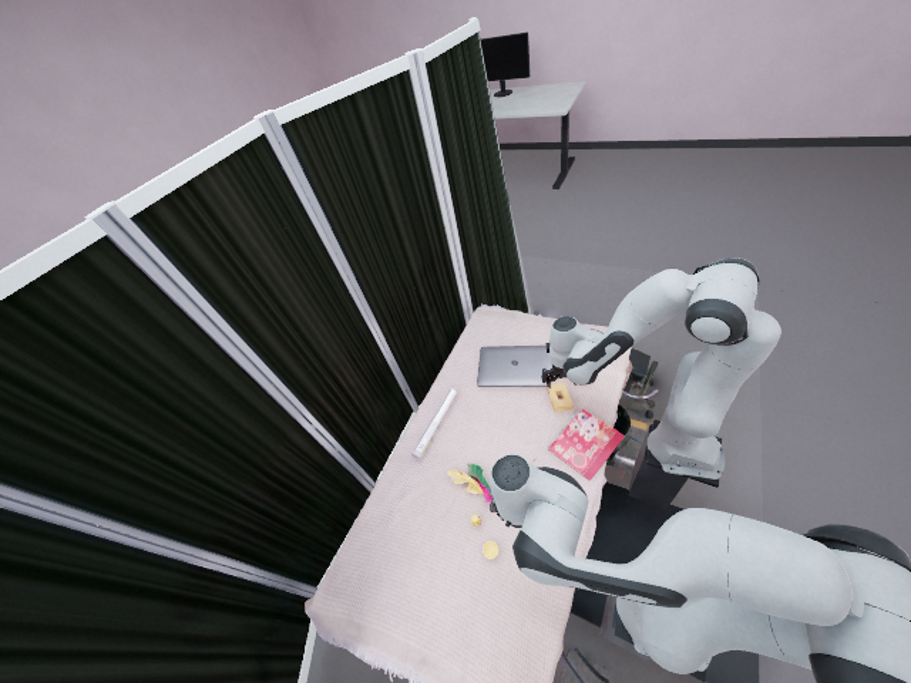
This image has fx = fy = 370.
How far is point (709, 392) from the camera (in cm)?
89.9
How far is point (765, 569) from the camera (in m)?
0.45
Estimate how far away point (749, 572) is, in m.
0.45
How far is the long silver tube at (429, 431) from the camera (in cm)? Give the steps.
True span ~ 32.4 cm
Opposite edges: (415, 457), (454, 388)
Span in pixels = sqrt((454 - 415)**2 + (457 - 388)**2) = 79 px
Depth = focal length * true span / span in pixels = 370 * 32.4 / 79 = 151.7 cm
